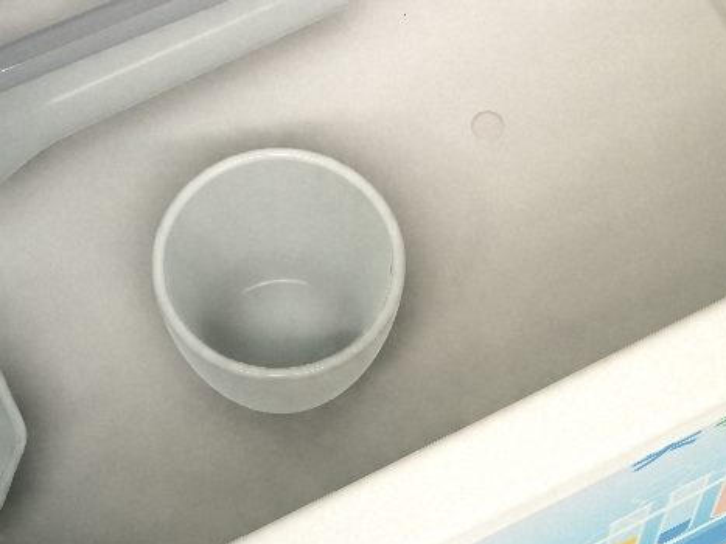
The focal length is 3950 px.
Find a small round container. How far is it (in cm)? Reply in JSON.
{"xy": [294, 261], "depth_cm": 72.2}
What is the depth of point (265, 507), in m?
0.709
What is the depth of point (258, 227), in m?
0.714
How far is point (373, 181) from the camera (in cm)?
73.4
